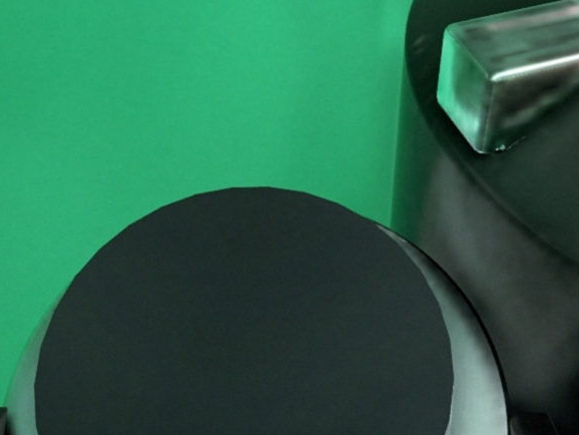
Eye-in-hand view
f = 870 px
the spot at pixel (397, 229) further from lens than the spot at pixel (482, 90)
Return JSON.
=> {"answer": true}
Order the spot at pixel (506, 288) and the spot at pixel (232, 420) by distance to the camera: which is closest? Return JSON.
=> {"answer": "spot at pixel (232, 420)"}
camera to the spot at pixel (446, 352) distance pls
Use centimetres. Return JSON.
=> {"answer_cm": 12.6}
